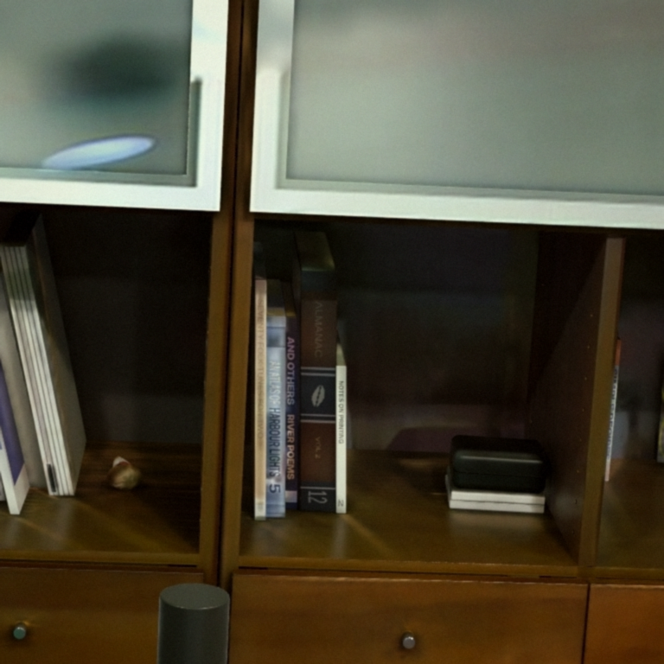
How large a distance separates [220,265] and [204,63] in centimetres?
19.4

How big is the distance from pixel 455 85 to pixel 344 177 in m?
0.13

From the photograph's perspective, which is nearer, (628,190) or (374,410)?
(628,190)

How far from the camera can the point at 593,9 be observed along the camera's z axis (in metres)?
1.86

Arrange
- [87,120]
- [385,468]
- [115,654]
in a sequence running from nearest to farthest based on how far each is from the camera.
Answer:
[87,120], [115,654], [385,468]

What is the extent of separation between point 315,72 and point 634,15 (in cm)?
29.9

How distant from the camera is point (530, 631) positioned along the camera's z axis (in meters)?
2.00

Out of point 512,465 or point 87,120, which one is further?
point 512,465

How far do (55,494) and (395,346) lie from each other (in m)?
0.44

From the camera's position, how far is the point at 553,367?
2.18 m

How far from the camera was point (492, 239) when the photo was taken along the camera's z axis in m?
2.30

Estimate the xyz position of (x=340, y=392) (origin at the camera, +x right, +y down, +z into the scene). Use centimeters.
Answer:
(0.8, 6.2, 208.8)

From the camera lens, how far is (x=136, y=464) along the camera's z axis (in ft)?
7.38

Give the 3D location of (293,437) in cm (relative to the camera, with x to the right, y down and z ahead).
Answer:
(-4.0, 11.0, 210.7)

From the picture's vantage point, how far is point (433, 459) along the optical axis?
91.73 inches

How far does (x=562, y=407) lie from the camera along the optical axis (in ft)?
6.96

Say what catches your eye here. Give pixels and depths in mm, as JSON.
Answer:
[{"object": "black box", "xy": [481, 457], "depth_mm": 2145}, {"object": "thin tall pale book", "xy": [260, 391], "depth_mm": 2052}, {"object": "flat white book", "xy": [533, 500], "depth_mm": 2151}, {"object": "tall white book", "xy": [55, 418], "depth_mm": 2107}]

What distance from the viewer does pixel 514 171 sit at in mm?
1891
